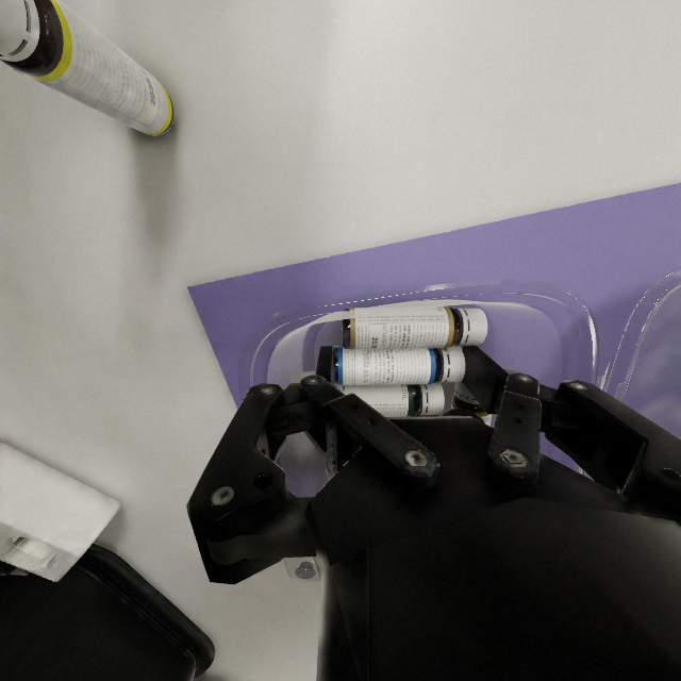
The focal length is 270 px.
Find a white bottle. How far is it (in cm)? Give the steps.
Position in the image: (121, 93)
Edges: (80, 102), (113, 44)
Apparent span = sqrt((113 - 80)^2 + (102 - 44)^2) = 67 px
Actual span: about 2.4 cm
Distance = focal length * actual span / apparent span = 270 * 2.4 / 67 = 9.7 cm
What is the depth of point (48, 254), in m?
0.160
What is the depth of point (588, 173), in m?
0.144
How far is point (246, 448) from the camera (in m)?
0.083
